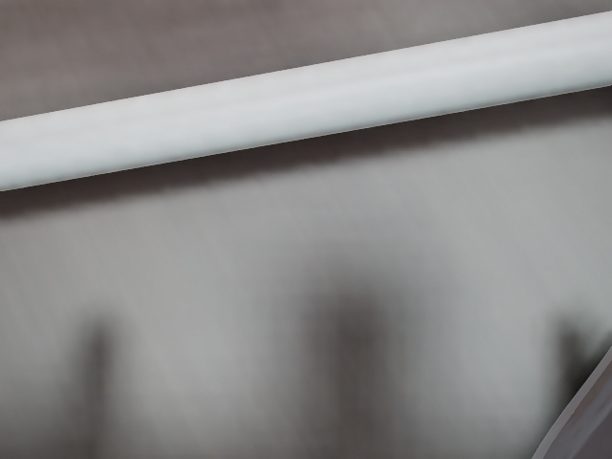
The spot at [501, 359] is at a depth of 135 millimeters.
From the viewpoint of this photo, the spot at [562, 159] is 142 millimeters away.
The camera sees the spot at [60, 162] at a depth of 119 millimeters.
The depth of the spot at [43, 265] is 148 millimeters.
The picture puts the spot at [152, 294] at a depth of 144 millimeters.
